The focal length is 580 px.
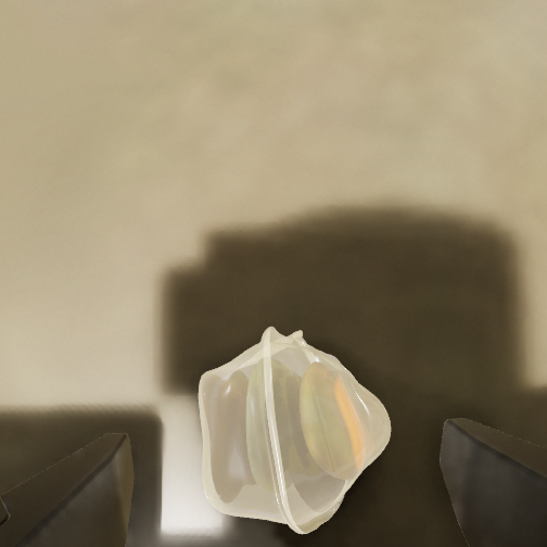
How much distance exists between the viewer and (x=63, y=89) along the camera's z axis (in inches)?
6.18

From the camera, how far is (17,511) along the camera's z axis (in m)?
0.065

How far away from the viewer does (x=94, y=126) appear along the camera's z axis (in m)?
0.153

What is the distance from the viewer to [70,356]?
13.0 cm

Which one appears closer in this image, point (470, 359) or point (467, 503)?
point (467, 503)

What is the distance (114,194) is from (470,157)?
0.099 metres

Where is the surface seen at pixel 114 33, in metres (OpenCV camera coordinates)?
(-0.048, -0.076, 0.165)

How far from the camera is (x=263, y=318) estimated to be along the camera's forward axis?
0.136 metres

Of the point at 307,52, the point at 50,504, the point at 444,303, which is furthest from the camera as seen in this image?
the point at 307,52

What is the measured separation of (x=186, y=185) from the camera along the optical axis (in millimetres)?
147

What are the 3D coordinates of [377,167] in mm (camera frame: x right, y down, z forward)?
(28, -29, 152)

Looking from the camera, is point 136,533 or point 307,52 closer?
point 136,533

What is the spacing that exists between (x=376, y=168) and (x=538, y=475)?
3.85 inches

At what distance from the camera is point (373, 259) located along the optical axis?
14.3cm

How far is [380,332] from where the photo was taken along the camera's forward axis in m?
0.137

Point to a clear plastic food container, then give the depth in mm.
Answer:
(322,432), 100 mm
